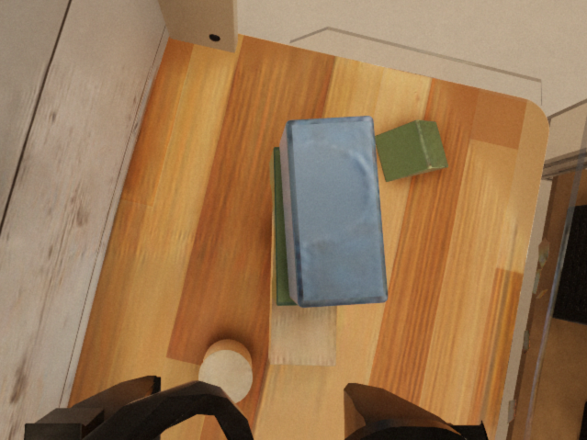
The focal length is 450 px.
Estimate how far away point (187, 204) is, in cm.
27.3
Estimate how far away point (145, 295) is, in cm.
26.9
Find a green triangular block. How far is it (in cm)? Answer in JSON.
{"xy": [421, 141], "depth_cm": 25.7}
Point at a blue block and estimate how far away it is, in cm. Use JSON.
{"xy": [330, 210], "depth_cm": 14.1}
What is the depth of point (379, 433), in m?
0.07
